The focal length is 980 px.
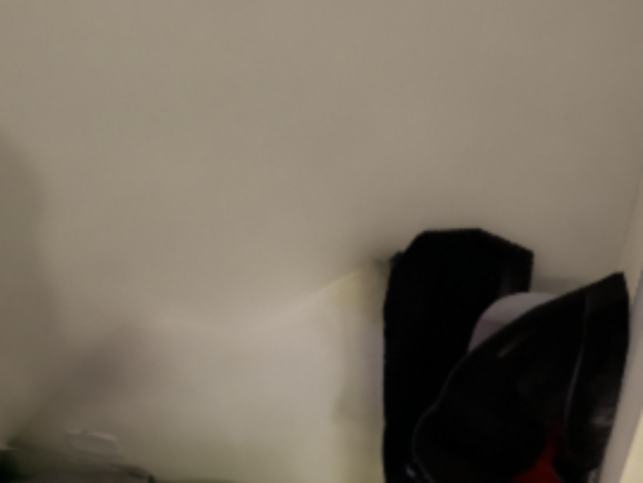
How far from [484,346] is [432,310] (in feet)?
0.925

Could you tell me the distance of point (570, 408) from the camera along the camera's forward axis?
1.122m

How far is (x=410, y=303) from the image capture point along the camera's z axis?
5.099 feet

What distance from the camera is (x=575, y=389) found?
3.645 ft

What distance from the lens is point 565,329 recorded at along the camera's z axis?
1.253 m

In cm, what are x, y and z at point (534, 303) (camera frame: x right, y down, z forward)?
(31.7, 9.3, 143.1)

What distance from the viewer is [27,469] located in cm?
217.3

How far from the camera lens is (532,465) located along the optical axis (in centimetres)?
126.6

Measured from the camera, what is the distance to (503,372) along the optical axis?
1215mm

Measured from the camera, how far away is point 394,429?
66.68 inches

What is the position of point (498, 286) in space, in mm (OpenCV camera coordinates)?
(274, 71, 1488)
